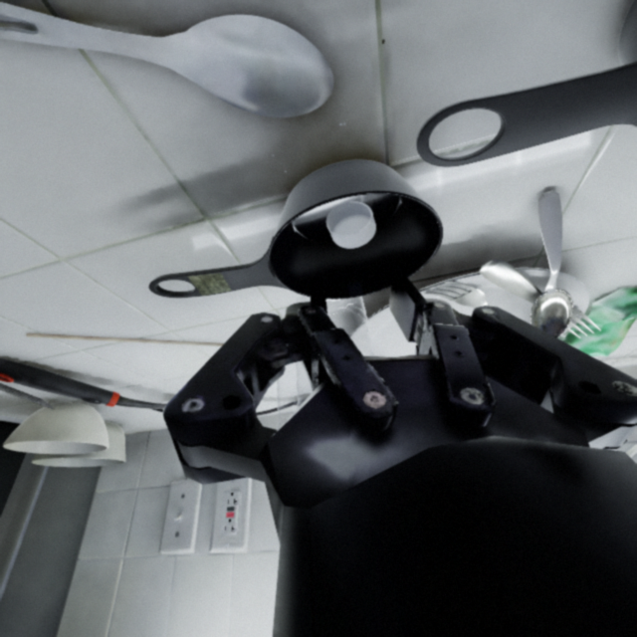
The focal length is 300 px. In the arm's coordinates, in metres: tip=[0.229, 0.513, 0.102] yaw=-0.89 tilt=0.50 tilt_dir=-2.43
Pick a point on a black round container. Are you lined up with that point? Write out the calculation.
Black round container: at (414, 222)
Spot straight below the gripper: (348, 240)
Error right in the picture ~ 0.038 m
Error up in the picture ~ 0.018 m
Picture right, in the arm's axes = (cos(yaw), sin(yaw)) = (cos(-0.89), sin(-0.89)) = (0.629, -0.777)
Picture up, in the arm's axes = (-sin(yaw), cos(yaw)) = (0.777, 0.629)
Move = error right * picture right + error up * picture up = 0.038 * (0.629, -0.777) + 0.018 * (0.777, 0.629) = (0.038, -0.018) m
Goal = tip + move = (0.229, 0.513) + (0.038, -0.018) = (0.267, 0.495) m
Length of the move = sqrt(0.038**2 + (-0.018)**2) = 0.042 m
Lined up (within 0.02 m)? 0.042 >= 0.02, so no
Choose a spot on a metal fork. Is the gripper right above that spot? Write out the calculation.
Metal fork: at (478, 297)
Spot straight below the gripper: (348, 240)
Error right in the picture ~ 0.110 m
Error up in the picture ~ -0.055 m
Picture right, in the arm's axes = (cos(yaw), sin(yaw)) = (cos(-0.89), sin(-0.89)) = (0.629, -0.777)
Picture up, in the arm's axes = (-sin(yaw), cos(yaw)) = (0.777, 0.629)
Move = error right * picture right + error up * picture up = 0.110 * (0.629, -0.777) + (-0.055) * (0.777, 0.629) = (0.026, -0.120) m
Goal = tip + move = (0.229, 0.513) + (0.026, -0.120) = (0.255, 0.393) m
Length of the move = sqrt(0.026**2 + (-0.120)**2) = 0.123 m
Lined up (within 0.02 m)? 0.123 >= 0.02, so no
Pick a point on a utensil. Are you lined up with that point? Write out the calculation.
Utensil: at (516, 284)
Spot straight below the gripper: (348, 240)
Error right in the picture ~ 0.125 m
Error up in the picture ~ -0.033 m
Picture right, in the arm's axes = (cos(yaw), sin(yaw)) = (cos(-0.89), sin(-0.89)) = (0.629, -0.777)
Picture up, in the arm's axes = (-sin(yaw), cos(yaw)) = (0.777, 0.629)
Move = error right * picture right + error up * picture up = 0.125 * (0.629, -0.777) + (-0.033) * (0.777, 0.629) = (0.053, -0.118) m
Goal = tip + move = (0.229, 0.513) + (0.053, -0.118) = (0.282, 0.395) m
Length of the move = sqrt(0.053**2 + (-0.118)**2) = 0.129 m
Lined up (within 0.02 m)? 0.129 >= 0.02, so no
